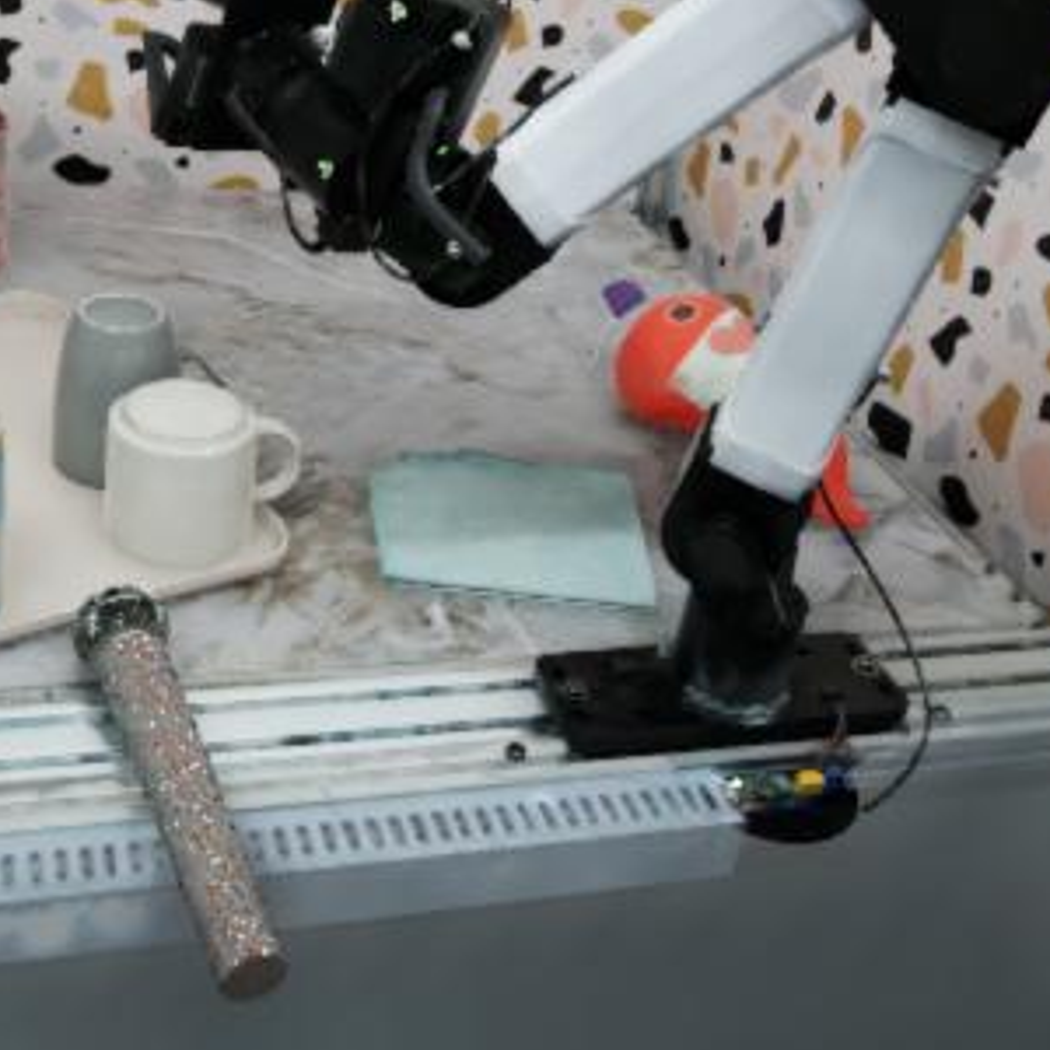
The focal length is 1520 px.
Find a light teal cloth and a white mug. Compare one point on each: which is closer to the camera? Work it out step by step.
Light teal cloth: at (526, 509), depth ≈ 95.8 cm
White mug: at (183, 512), depth ≈ 84.2 cm
Depths: 84.2 < 95.8
Answer: white mug
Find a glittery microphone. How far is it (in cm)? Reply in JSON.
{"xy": [211, 890], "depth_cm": 62.6}
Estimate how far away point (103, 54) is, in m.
1.351
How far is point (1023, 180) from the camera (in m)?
1.074
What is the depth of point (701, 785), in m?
0.776
